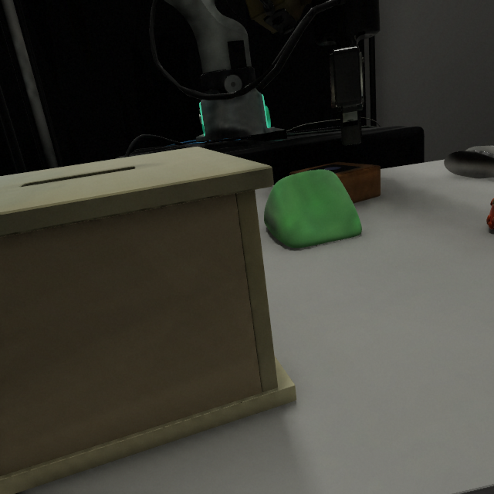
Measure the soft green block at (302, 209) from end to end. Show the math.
Actual size: about 9.1 cm
Edges: (264, 217), (351, 199)
Apparent size = sqrt((351 - 264)^2 + (217 - 199)^2) = 89 px
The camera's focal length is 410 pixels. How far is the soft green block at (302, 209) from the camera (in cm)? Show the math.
Depth = focal length * actual size / apparent size = 410 * 9.1 / 89 = 41.9 cm
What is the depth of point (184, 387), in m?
0.17
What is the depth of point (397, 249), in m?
0.35
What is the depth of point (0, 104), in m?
1.55
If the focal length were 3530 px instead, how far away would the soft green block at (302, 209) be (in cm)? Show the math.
Depth = focal length * actual size / apparent size = 3530 * 9.1 / 89 = 360.9 cm
